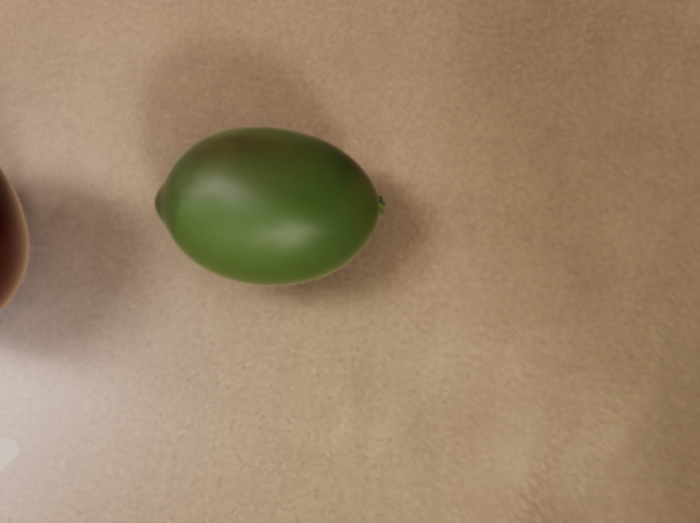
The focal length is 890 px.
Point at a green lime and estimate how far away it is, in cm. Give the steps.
Location: (255, 231)
Endpoints: (176, 160), (358, 251)
Span in the image = √((358 − 176)² + (251 − 160)²) = 203 px
Physical span ≈ 7.2 cm
Depth = focal length × physical span ÷ span in the image = 890 × 7.2 ÷ 203 = 31.6 cm
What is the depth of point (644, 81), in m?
0.37
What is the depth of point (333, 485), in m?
0.34
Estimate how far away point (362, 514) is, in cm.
33.4
